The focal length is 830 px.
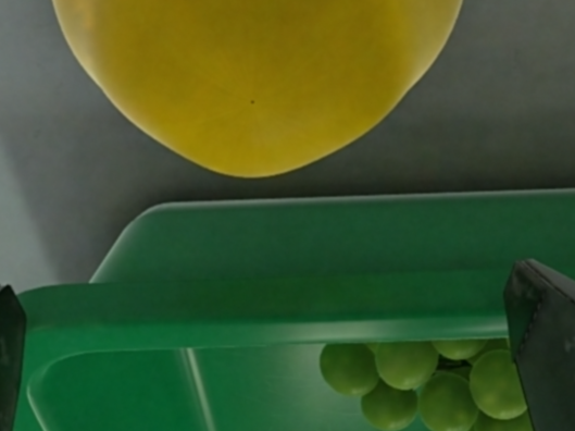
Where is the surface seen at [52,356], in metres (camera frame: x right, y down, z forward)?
(-0.054, 0.032, 0.191)

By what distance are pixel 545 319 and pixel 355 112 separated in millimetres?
43

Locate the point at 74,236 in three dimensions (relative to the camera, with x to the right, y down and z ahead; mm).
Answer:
(-66, 7, 260)

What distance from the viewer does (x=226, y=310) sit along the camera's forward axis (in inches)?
7.16

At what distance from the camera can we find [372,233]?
0.730ft

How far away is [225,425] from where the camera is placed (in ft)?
1.103

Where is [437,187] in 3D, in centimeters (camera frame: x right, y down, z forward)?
(4.5, -0.8, 24.4)

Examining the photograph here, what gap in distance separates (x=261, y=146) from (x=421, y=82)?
106mm

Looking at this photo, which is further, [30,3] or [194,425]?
[194,425]

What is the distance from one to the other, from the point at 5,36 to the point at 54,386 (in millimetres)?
89

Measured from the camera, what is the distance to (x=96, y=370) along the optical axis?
9.35 inches

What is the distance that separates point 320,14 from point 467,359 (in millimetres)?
158

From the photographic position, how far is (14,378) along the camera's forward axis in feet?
0.466

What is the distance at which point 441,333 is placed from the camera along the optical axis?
184 mm

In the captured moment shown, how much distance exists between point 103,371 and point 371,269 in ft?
0.289

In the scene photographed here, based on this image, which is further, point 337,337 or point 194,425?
point 194,425

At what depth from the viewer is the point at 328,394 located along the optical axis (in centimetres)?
32.0

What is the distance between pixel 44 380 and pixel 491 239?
0.120m

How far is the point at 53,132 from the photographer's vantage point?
230mm

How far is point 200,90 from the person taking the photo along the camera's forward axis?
115 mm
